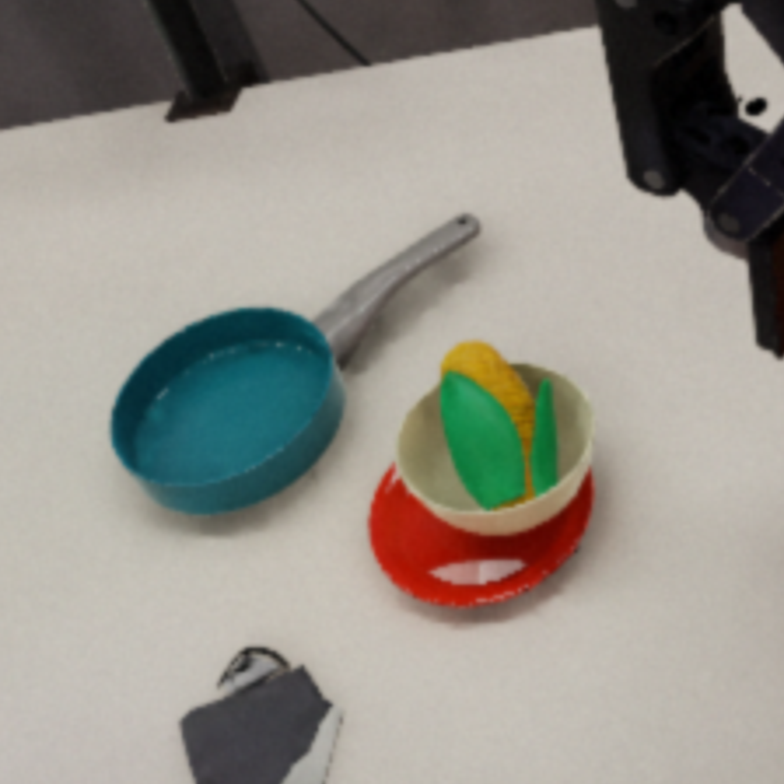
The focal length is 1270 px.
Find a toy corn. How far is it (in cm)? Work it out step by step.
Pixel: (495, 460)
Edge pixels: (444, 429), (555, 417)
Span in the image = sqrt((555 - 444)**2 + (429 - 417)**2) = 112 px
Real span ~ 4.4 cm
Depth = focal length * real span / span in the image = 1270 * 4.4 / 112 = 49.9 cm
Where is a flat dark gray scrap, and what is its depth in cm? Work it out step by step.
Pixel: (257, 750)
Edge pixels: (189, 764), (346, 711)
Span in the image = sqrt((346 - 189)**2 + (764 - 711)**2) = 166 px
Real span ~ 6.6 cm
Depth = focal length * real span / span in the image = 1270 * 6.6 / 166 = 50.5 cm
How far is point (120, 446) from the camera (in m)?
0.610
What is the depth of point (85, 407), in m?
0.674
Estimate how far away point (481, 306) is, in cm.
61.4
